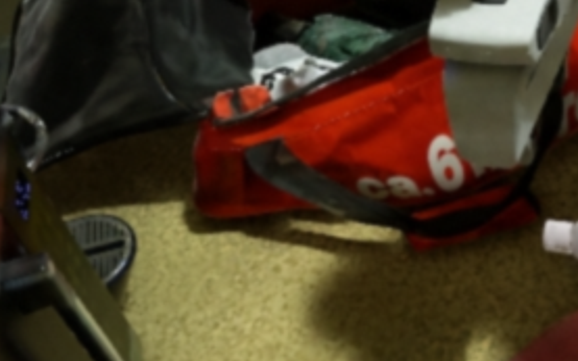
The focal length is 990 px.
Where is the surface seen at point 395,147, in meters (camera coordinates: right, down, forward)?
(0.088, -0.027, 0.823)

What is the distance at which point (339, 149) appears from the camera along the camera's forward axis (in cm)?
83.3

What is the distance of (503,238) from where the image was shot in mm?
819

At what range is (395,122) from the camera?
81.7cm

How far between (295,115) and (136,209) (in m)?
0.205

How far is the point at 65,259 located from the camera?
0.681 m

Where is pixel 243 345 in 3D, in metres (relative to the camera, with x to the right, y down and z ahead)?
(-0.038, 0.135, 0.810)

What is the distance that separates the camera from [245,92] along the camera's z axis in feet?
2.896

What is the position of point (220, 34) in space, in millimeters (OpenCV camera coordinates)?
(-67, -141, 964)

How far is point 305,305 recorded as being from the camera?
82.2 centimetres

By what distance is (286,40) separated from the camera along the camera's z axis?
3.347 feet

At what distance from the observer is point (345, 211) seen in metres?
0.824

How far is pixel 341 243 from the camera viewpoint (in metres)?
0.860
